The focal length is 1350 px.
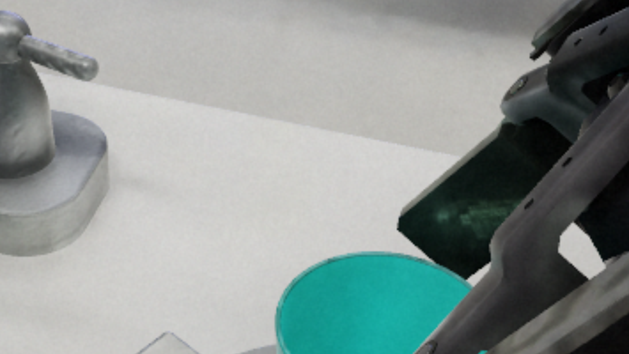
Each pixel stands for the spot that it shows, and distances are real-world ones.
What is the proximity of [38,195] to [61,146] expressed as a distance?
2.7 cm

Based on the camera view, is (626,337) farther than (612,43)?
No

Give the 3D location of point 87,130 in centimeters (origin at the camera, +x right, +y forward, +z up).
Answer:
(-7.5, 44.6, 1.6)

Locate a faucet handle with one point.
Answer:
[4, 94]

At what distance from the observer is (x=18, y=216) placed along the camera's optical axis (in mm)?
409

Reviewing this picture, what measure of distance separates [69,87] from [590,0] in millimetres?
251

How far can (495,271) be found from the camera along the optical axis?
219 mm

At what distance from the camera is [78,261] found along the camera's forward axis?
16.46 inches

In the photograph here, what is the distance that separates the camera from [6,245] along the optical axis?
0.41 meters

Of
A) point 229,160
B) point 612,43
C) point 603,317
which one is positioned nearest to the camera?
point 603,317

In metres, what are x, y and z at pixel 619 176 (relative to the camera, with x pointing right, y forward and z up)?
(0.049, 0.218, 0.000)

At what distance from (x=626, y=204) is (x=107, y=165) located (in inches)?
10.23

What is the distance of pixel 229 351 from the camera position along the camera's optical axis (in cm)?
39.2

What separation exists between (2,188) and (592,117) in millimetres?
225

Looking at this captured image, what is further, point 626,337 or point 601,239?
point 601,239

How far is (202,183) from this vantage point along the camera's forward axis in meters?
0.45

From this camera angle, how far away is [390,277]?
0.31 m

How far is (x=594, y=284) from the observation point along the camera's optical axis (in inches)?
7.04
